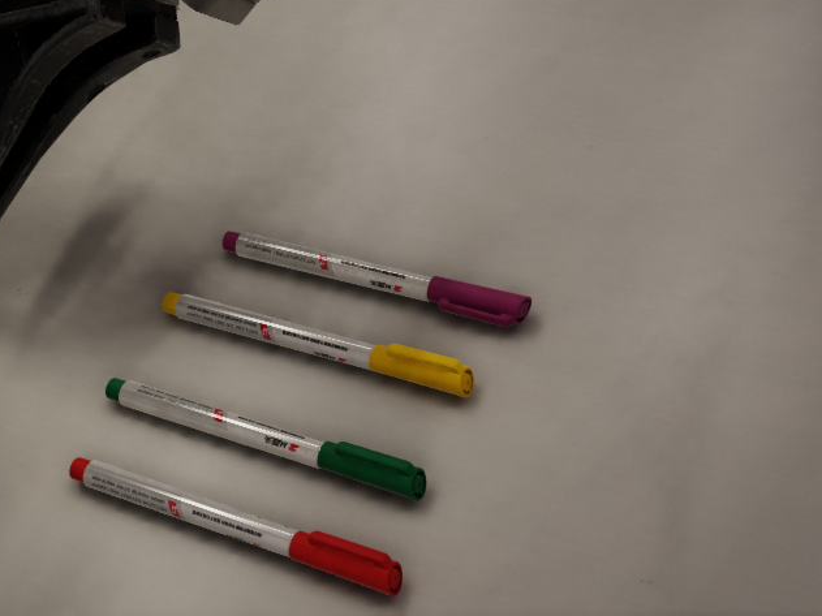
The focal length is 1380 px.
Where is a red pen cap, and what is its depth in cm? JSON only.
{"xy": [368, 560], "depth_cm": 48.6}
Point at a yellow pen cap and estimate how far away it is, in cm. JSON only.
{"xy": [400, 367], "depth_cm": 54.3}
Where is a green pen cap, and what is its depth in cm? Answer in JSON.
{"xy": [408, 477], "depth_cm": 50.6}
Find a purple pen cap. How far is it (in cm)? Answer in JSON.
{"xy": [459, 297], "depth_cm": 56.1}
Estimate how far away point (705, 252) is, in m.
0.567
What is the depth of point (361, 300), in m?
0.584
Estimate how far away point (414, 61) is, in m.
0.681
